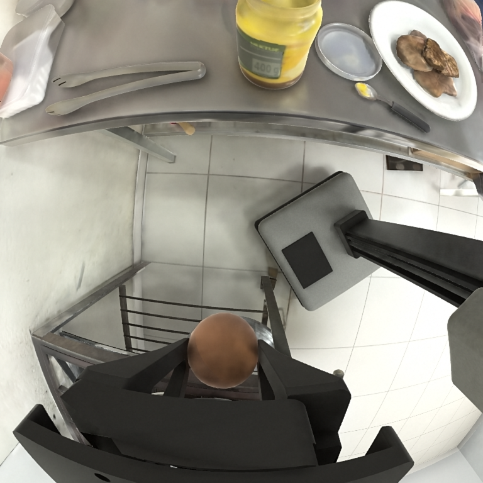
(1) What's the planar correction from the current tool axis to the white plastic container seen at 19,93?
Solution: Left 314 millimeters, up 264 millimeters.
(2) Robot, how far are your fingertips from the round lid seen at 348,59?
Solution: 369 millimeters.
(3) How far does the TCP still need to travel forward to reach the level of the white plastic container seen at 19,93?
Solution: 111 millimeters.
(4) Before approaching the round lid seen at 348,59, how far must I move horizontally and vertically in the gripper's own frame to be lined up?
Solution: Right 158 millimeters, up 290 millimeters.
